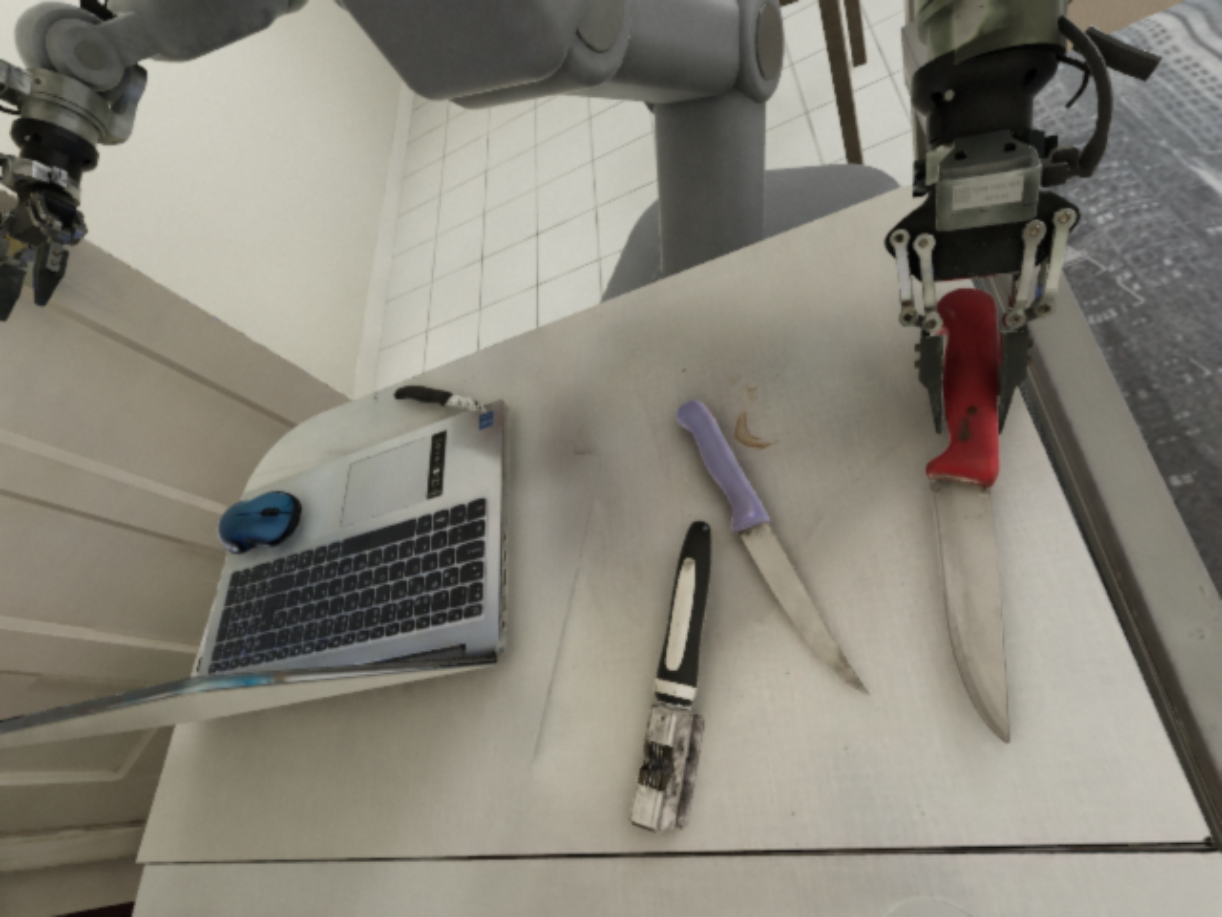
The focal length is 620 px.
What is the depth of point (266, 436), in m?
1.030
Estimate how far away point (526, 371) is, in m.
0.606
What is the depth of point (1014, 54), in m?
0.305
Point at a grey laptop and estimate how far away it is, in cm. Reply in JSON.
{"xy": [407, 535], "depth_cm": 56.3}
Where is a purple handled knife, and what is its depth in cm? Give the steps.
Pixel: (718, 463)
Edge pixels: (683, 403), (838, 678)
Span in the image = √((838 − 683)² + (678 − 403)²) = 316 px
Actual span ≈ 21.8 cm
Depth = focal length × actual span / span in the image = 620 × 21.8 / 316 = 42.8 cm
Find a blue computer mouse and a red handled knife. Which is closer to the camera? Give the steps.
Blue computer mouse: at (268, 511), depth ≈ 63.2 cm
Red handled knife: at (972, 618), depth ≈ 33.1 cm
Compare the depths: 33.1 < 63.2
Answer: red handled knife
